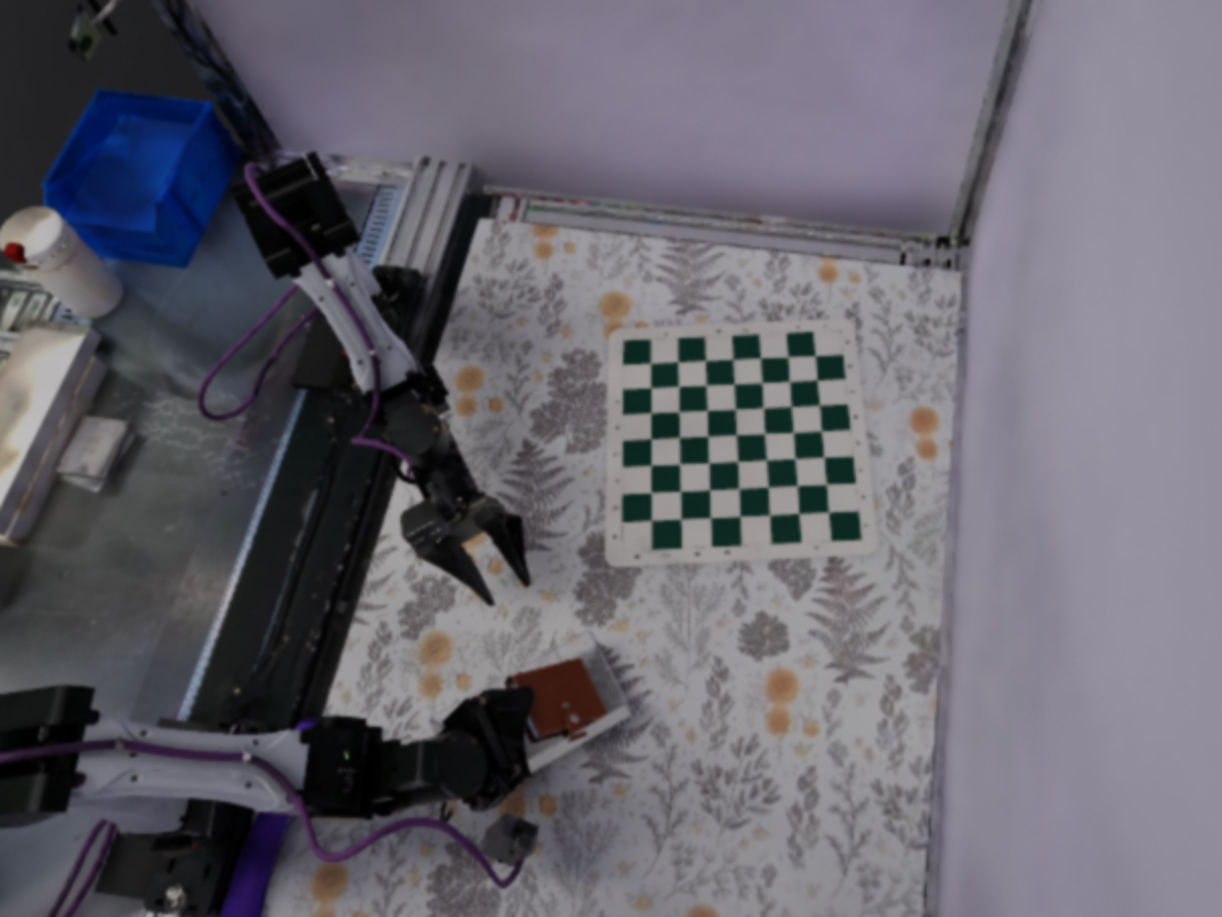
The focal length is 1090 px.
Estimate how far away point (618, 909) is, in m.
1.162
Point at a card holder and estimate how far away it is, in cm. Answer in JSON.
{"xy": [565, 693], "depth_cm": 122.2}
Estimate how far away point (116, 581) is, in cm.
133.5
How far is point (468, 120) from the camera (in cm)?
155.3
